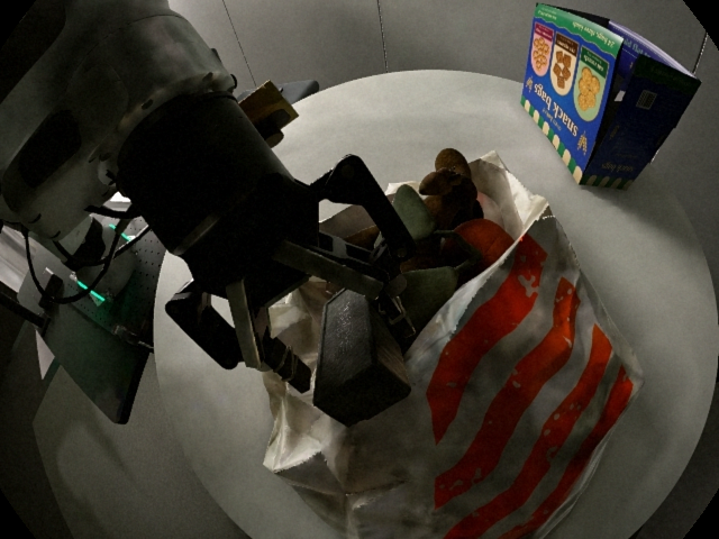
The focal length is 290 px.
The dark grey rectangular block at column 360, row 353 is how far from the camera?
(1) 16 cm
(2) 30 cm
1

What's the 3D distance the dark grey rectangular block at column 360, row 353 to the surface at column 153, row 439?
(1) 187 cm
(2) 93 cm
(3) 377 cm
1

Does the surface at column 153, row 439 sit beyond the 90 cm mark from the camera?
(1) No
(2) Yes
2

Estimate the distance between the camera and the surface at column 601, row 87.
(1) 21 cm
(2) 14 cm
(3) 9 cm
1

